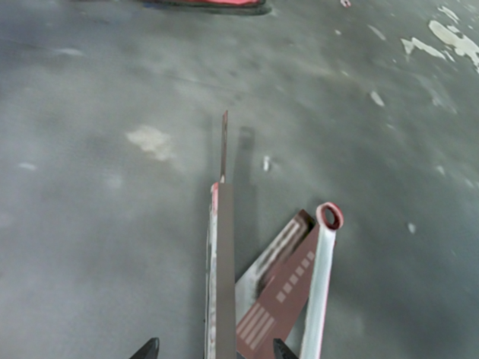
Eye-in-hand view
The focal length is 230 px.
How distant is the large silver combination wrench located at (310, 336) from the gripper fingertips?
8.8 cm
Does the surface at (282, 293) appear on the right-hand side relative to the gripper?
yes
fingers to the surface at (248, 338) how far
5.8 cm
Lateral shift needed to align the end effector with the surface at (224, 1)?
0.3 cm to the right
In the wrist camera's image, what's the vertical gap between the surface at (224, 1) and the gripper's pointing direction?
29.0 cm up
Is the gripper going to be short of the surface at (224, 1) even after moving 10 cm in the direction it points?
yes
